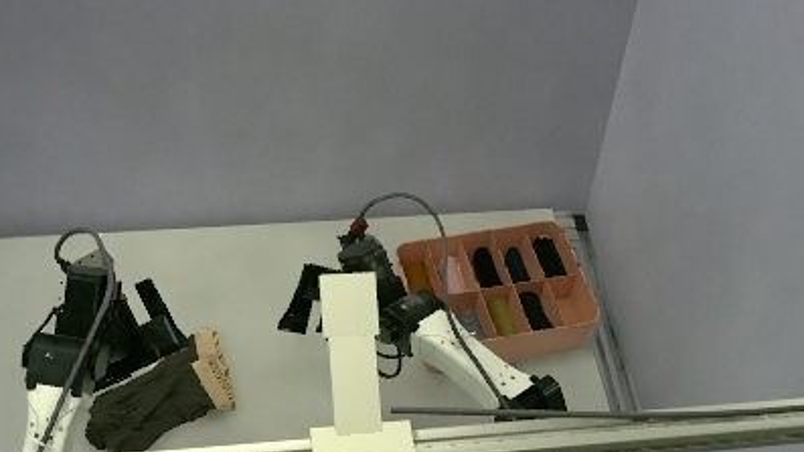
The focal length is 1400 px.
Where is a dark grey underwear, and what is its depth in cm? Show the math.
Position in the image: (191, 375)
Edges: (85, 431), (227, 365)
Size in the image = sqrt((227 - 85)**2 + (431 - 365)**2) = 157 px
Physical size ~ 25.4 cm
Distance = focal length * physical size / size in the image = 1400 * 25.4 / 157 = 226.5 cm
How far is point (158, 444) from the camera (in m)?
2.198
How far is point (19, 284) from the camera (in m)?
2.360
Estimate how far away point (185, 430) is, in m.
2.219
